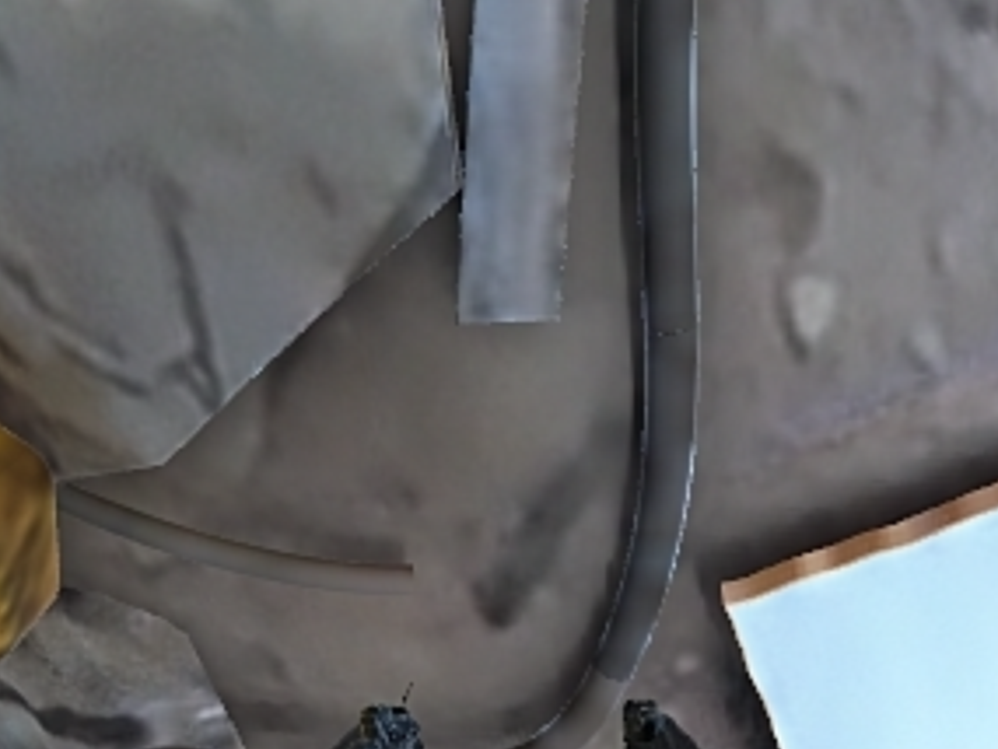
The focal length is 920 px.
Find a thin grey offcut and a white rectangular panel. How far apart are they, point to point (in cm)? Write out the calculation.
Thin grey offcut: at (509, 152), depth: about 14.7 cm
White rectangular panel: at (954, 680), depth: about 17.4 cm
Difference across the image: about 13.5 cm
Depth difference = 17.4 - 14.7 = 2.7 cm
Distance = sqrt(difference across the image^2 + depth difference^2) = sqrt(13.5^2 + 2.7^2) = 13.8 cm
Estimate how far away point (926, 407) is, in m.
0.171
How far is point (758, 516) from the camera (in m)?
0.182
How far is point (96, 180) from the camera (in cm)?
15.1
